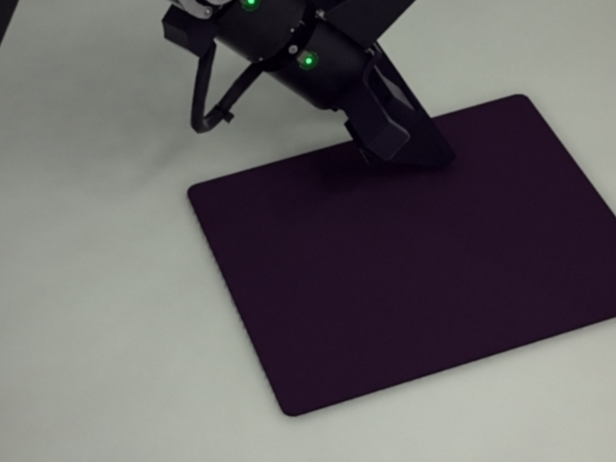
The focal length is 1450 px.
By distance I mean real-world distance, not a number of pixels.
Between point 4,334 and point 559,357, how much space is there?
343 millimetres

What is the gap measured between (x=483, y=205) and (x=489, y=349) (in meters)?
0.121

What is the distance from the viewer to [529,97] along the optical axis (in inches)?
40.42

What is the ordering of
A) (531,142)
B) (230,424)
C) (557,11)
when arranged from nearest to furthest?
1. (230,424)
2. (531,142)
3. (557,11)

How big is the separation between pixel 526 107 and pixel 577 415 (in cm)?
26.3

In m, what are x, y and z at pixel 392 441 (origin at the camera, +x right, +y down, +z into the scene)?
(0.048, 0.120, 0.830)

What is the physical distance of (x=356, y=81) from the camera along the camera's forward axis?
91.0 centimetres

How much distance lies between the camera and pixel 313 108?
3.399 ft

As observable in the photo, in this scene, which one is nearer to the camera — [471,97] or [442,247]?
[442,247]

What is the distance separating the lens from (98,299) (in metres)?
0.924

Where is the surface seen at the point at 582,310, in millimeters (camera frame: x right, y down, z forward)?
(167, 48, 883)

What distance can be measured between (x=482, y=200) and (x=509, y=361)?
0.133m

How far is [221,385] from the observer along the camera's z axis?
86.8cm

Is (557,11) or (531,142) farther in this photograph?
(557,11)

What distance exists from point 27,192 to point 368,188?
235mm

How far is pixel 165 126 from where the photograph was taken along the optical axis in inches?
40.75

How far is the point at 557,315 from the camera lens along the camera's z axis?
0.881m

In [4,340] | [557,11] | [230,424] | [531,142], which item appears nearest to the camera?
[230,424]

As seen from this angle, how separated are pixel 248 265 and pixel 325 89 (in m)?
0.123

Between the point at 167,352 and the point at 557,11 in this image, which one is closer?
the point at 167,352

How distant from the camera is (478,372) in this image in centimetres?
86.0

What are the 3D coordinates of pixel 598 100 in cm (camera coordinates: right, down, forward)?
(20.3, -9.1, 101.8)

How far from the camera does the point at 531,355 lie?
34.09 inches
